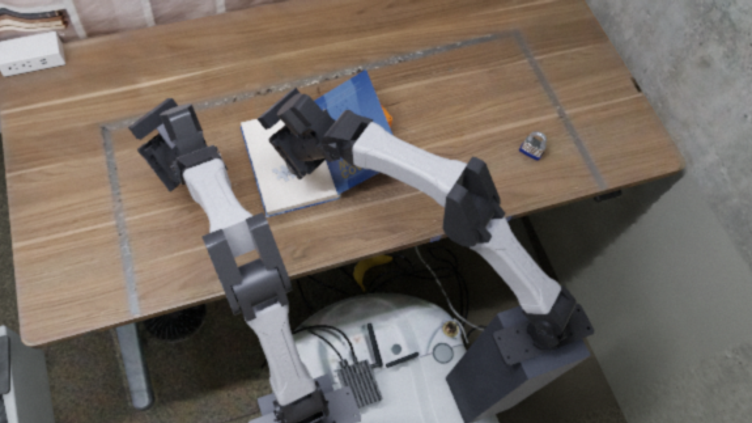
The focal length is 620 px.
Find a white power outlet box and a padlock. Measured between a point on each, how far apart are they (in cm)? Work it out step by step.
White power outlet box: at (46, 51), depth ≈ 141.2 cm
Padlock: at (532, 151), depth ≈ 139.5 cm
Offset across the image ≈ 112.7 cm
Depth offset = 141.2 - 139.5 = 1.7 cm
Distance = √(offset across the image² + depth offset²) = √(112.7² + 1.7²) = 112.7 cm
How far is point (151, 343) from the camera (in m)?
2.044
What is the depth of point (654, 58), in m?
1.461
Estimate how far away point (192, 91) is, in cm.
144.3
